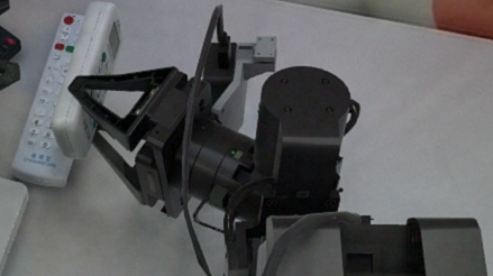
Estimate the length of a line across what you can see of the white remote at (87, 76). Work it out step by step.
Actual size ≈ 12.8 cm
Endpoints: (63, 155), (111, 2)
Size in pixels = √((111 - 63)² + (155 - 2)²) = 160 px
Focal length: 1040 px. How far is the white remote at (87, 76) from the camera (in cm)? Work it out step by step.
Depth = focal length · actual size / size in pixels = 1040 · 12.8 / 160 = 83.2 cm
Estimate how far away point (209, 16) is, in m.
1.008
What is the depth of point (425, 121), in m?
0.952
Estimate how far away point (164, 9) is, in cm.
101.3
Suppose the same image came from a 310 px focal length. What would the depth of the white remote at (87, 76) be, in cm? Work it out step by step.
Depth = focal length · actual size / size in pixels = 310 · 12.8 / 160 = 24.8 cm
